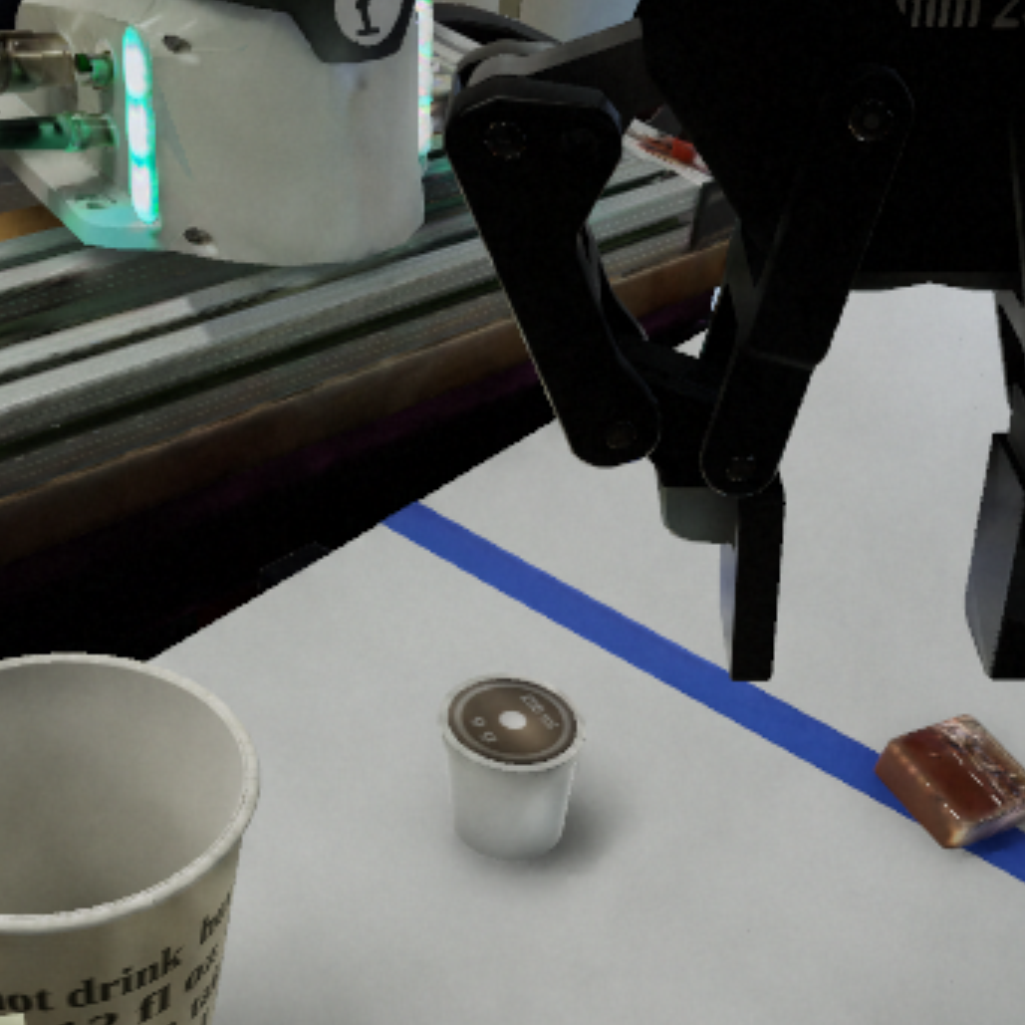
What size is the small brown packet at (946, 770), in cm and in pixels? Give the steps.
Real size ~ 4.7 cm
Edge pixels: (911, 732), (1003, 830)
Apparent size = sqrt((1003 - 911)**2 + (830 - 732)**2) = 134 px
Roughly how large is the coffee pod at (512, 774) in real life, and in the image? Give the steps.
Real size ~ 5.9 cm
Edge pixels: (512, 673), (512, 859)
Apparent size = 859 - 673 = 186 px
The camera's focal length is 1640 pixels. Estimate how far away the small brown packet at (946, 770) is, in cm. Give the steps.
Depth = focal length * real size / apparent size = 1640 * 4.7 / 134 = 57.5 cm
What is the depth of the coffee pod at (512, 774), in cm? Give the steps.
Depth = focal length * real size / apparent size = 1640 * 5.9 / 186 = 52.0 cm
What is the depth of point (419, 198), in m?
0.743
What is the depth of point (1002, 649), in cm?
27.2
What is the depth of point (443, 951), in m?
0.491
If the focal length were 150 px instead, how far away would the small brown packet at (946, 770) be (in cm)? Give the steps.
Depth = focal length * real size / apparent size = 150 * 4.7 / 134 = 5.3 cm
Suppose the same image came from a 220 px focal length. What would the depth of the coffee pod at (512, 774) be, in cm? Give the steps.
Depth = focal length * real size / apparent size = 220 * 5.9 / 186 = 7.0 cm
